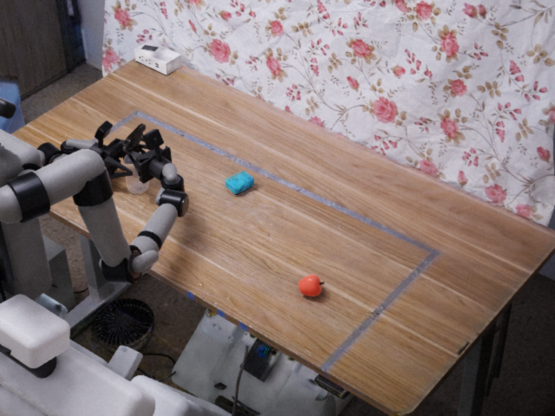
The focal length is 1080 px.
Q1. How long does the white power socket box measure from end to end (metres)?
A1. Best guess, 0.15 meters.

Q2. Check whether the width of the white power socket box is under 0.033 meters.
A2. no

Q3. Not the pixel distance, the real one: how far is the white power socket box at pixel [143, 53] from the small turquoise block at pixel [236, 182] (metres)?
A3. It comes to 0.70 meters.

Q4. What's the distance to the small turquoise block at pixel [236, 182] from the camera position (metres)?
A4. Its depth is about 2.91 meters.

